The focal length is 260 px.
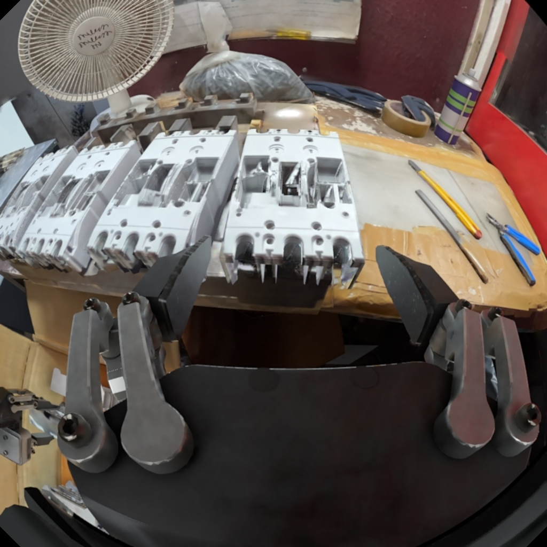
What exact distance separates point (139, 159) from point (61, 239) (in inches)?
3.51

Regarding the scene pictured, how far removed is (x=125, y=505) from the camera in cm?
2.3

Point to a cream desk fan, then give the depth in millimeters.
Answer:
(106, 46), 212 millimeters

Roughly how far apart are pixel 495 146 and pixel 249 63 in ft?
1.837

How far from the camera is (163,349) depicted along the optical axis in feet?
0.252

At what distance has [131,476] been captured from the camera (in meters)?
0.028

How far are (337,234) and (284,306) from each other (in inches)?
3.84

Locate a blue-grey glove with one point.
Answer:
[423,110]

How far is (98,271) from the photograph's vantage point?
0.186 m

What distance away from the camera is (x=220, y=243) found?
0.184 metres

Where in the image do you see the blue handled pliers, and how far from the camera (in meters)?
(529,247), 0.252 meters

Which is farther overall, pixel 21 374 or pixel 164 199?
pixel 21 374

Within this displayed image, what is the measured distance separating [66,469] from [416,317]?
2.106 feet

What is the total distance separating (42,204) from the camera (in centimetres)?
16.6

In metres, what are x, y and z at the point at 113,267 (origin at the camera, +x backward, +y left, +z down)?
(-0.168, 0.121, -0.005)

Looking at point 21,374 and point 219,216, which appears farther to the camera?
point 21,374

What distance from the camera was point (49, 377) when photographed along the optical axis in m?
0.331

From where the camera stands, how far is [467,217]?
10.68 inches

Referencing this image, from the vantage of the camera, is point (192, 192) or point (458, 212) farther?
point (458, 212)

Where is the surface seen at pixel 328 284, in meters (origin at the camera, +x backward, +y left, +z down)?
(-0.175, -0.038, 0.008)
